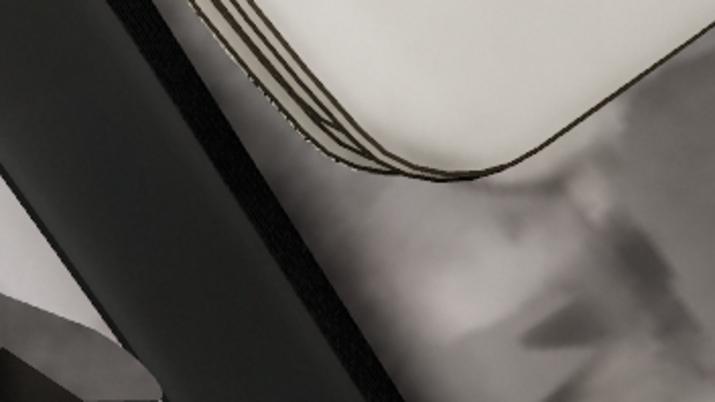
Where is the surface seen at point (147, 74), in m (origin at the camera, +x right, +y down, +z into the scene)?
(-0.038, -0.023, 0.234)

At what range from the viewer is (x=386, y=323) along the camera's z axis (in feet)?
0.874

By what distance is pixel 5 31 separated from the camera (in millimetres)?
237

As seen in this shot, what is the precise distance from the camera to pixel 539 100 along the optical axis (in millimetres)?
178

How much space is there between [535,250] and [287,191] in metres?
0.053

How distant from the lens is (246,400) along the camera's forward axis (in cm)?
25.9

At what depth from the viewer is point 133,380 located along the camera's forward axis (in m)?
0.150

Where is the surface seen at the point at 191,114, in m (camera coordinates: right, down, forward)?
(-0.031, -0.016, 0.241)

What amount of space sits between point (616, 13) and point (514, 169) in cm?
7.4

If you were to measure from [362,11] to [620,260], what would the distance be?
96mm

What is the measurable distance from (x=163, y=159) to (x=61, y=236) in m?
0.030

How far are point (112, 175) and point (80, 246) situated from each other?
0.060ft

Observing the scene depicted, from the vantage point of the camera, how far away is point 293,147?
10.03 inches

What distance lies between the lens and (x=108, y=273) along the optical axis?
254mm

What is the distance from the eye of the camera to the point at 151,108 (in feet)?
0.775

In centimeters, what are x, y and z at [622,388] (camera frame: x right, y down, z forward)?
(5.6, 4.0, 25.9)

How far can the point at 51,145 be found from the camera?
9.64 inches
